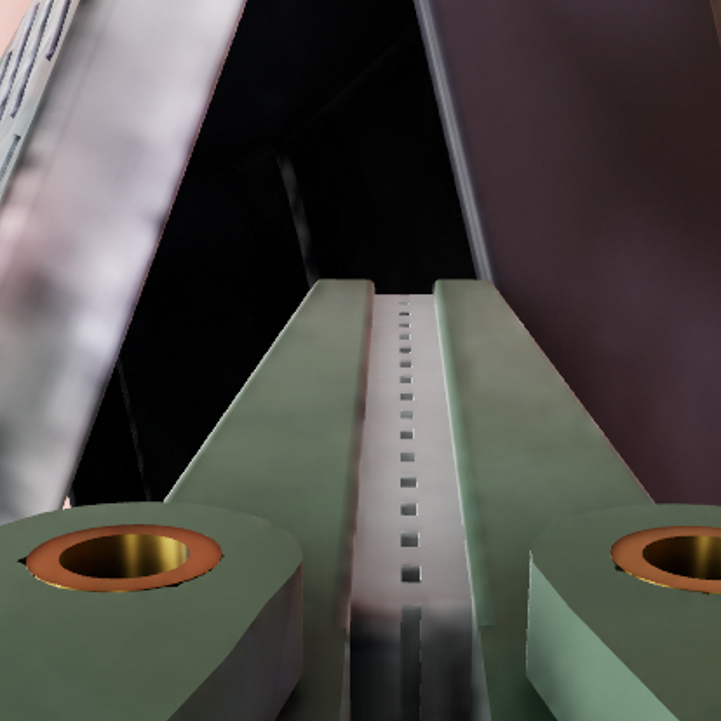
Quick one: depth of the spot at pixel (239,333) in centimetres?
22.4

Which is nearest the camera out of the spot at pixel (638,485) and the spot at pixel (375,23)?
spot at pixel (638,485)

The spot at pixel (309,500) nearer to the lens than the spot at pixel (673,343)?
Yes

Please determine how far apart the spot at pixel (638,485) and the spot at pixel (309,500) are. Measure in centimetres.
1.5

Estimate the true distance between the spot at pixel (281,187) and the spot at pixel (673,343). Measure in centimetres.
10.0

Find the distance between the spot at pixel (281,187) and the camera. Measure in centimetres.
22.2

